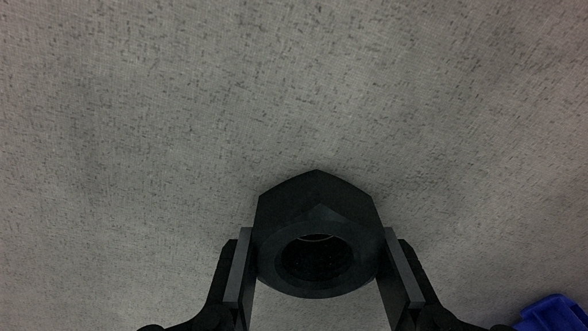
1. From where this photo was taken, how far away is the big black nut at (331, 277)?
It's roughly 12.3 cm from the lens.
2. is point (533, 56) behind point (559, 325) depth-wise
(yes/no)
no
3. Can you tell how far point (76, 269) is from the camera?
Close to 16.0 cm.
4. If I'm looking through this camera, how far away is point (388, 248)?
10.5 cm from the camera.
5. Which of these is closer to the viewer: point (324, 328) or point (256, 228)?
I'd say point (256, 228).
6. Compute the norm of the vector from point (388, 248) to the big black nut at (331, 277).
The distance is about 3.3 cm.
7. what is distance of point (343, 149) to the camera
Roughly 11.5 cm.
